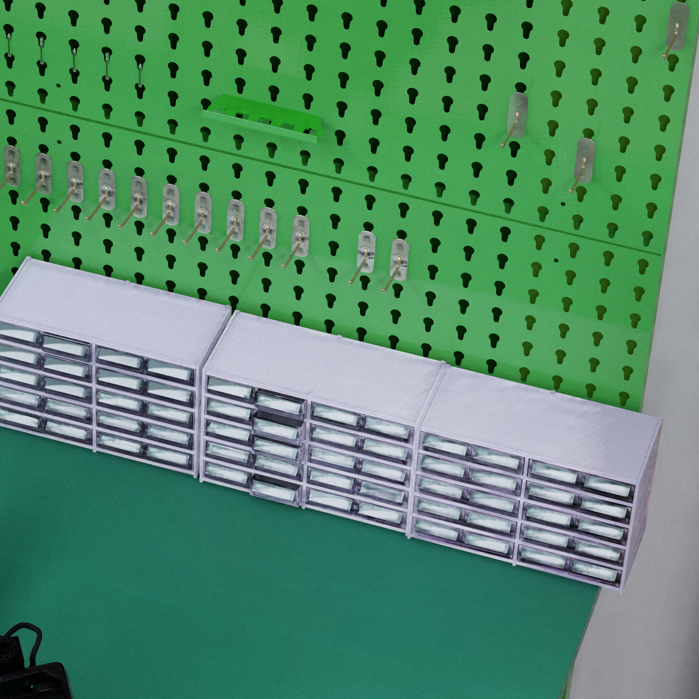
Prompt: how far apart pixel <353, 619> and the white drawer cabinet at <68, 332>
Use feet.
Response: 2.0 feet

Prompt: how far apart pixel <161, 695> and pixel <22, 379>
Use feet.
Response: 1.9 feet

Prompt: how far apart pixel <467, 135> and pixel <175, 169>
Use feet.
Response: 1.5 feet

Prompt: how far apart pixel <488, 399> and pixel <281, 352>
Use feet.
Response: 1.0 feet

